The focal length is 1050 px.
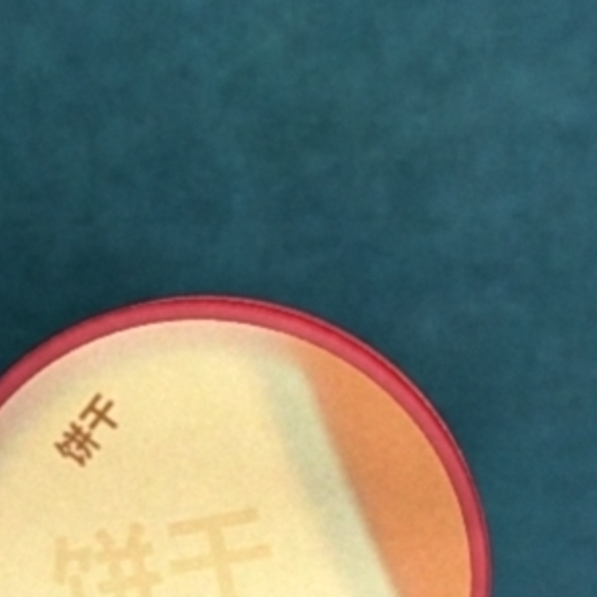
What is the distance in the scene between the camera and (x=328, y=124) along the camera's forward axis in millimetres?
323

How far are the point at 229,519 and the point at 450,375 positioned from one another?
0.124 m

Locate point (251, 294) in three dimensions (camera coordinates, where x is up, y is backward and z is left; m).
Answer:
(0.001, -0.327, 0.014)

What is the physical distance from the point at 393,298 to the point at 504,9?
0.090 m

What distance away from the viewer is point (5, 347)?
1.096 feet

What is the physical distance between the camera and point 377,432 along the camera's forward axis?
0.705ft

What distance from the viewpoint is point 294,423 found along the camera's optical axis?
0.709 ft

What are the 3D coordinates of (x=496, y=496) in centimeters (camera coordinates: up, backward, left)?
(-6.3, -32.5, -6.3)

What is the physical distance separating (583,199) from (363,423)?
0.138 meters

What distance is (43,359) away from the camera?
0.219 meters

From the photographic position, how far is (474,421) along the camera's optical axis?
0.324m

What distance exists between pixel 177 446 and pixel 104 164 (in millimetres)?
134

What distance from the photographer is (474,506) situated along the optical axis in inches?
8.43

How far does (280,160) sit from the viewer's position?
32.5 cm

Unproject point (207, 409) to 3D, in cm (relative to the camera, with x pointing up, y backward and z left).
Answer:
(-2.3, -21.7, 1.8)

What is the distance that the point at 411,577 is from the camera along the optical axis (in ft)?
0.709
